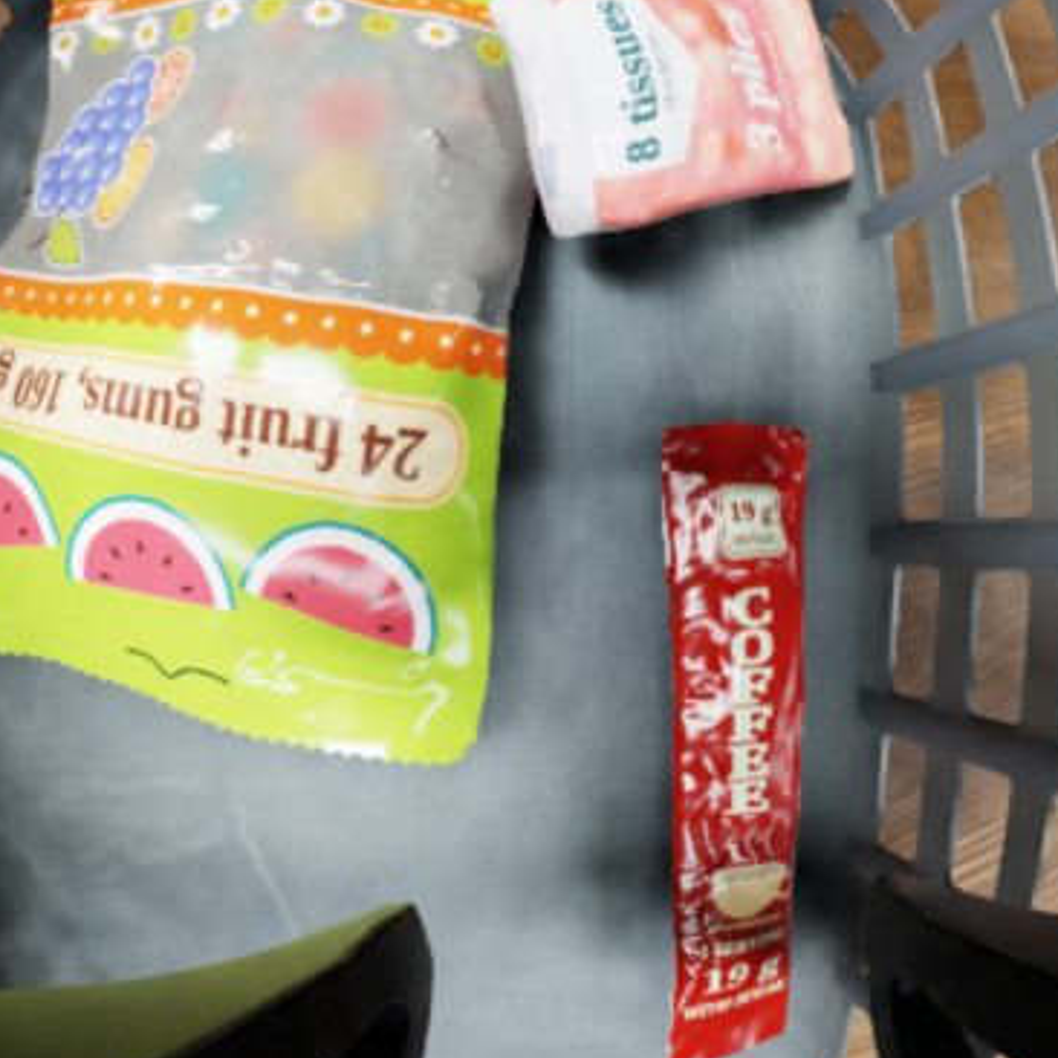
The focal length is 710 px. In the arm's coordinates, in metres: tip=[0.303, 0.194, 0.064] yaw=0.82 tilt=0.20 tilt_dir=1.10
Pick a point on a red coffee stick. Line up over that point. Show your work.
Red coffee stick: pixel (721, 917)
Where the gripper would land: (566, 771)
Error right in the picture ≈ 0.031 m
Error up in the picture ≈ -0.033 m
Picture right, in the arm's axes = (cos(yaw), sin(yaw)) = (cos(0.82), sin(0.82)) = (0.682, 0.731)
Picture up, in the arm's axes = (-sin(yaw), cos(yaw)) = (-0.731, 0.682)
Move = error right × picture right + error up × picture up = 0.031 × (0.682, 0.731) + (-0.033) × (-0.731, 0.682) = (0.045, 0.000) m
Target = tip + move = (0.303, 0.194) + (0.045, 0.000) = (0.348, 0.194) m
Length of the move = √(0.045² + 0.000²) = 0.045 m
Lined up before moving (within 0.02 m)? 0.045 ≥ 0.02, so no
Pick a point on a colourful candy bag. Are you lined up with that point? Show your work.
Colourful candy bag: pixel (169, 302)
Where the gripper would land: (566, 771)
Error right in the picture ≈ -0.075 m
Error up in the picture ≈ 0.091 m
Picture right, in the arm's axes = (cos(yaw), sin(yaw)) = (cos(0.82), sin(0.82)) = (0.682, 0.731)
Picture up, in the arm's axes = (-sin(yaw), cos(yaw)) = (-0.731, 0.682)
Move = error right × picture right + error up × picture up = -0.075 × (0.682, 0.731) + 0.091 × (-0.731, 0.682) = (-0.118, 0.007) m
Target = tip + move = (0.303, 0.194) + (-0.118, 0.007) = (0.185, 0.201) m
Length of the move = √((-0.118)² + 0.007²) = 0.118 m
Lined up (within 0.02 m)? 0.118 ≥ 0.02, so no
